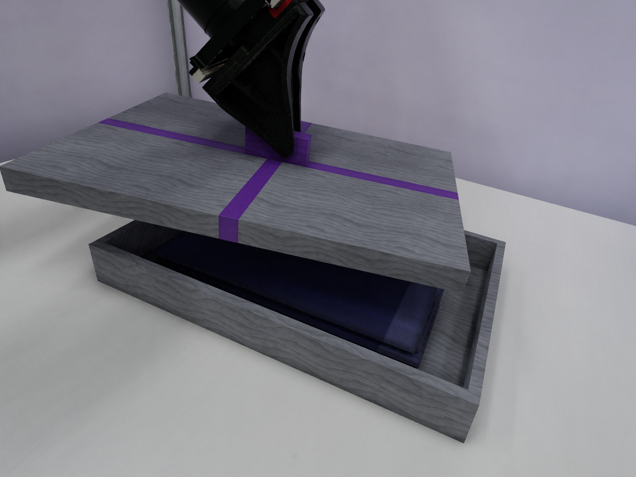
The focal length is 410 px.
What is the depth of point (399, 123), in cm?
66.7
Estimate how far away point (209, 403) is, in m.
0.269
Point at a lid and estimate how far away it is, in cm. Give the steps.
Position in the image: (156, 175)
Opposite edges: (68, 135), (462, 224)
Span in the image = √((462 - 68)² + (224 - 135)²) = 404 px
Actual span ≈ 33.3 cm
Depth = focal length × actual span / span in the image = 410 × 33.3 / 404 = 33.8 cm
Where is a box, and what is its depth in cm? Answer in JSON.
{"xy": [385, 380], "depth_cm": 26.7}
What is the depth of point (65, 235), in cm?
40.9
